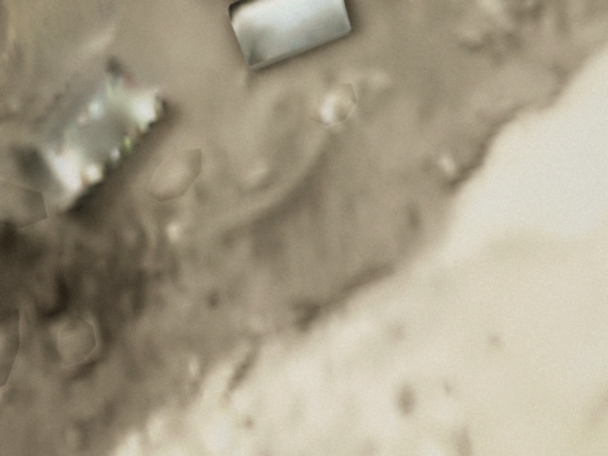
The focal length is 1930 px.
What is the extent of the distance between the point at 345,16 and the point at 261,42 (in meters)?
0.039

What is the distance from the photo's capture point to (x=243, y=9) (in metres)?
0.842

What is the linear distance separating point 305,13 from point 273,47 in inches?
0.80

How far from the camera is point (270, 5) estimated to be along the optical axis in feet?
2.753

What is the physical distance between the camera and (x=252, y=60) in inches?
33.12

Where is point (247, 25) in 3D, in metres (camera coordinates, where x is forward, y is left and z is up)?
(0.841, 0.025, 0.088)

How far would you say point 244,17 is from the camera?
33.14 inches

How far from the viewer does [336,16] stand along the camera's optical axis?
0.831 m

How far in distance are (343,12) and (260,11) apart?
0.037m

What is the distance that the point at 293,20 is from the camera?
32.88 inches

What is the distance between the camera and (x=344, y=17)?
0.830 metres

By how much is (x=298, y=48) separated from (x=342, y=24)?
2.2cm

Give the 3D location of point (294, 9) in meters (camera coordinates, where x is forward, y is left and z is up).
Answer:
(0.836, 0.004, 0.094)

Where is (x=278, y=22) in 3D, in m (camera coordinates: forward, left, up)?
(0.837, 0.011, 0.089)

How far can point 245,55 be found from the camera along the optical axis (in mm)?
843

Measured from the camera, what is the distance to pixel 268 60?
2.760ft

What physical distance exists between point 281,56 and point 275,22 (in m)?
0.015
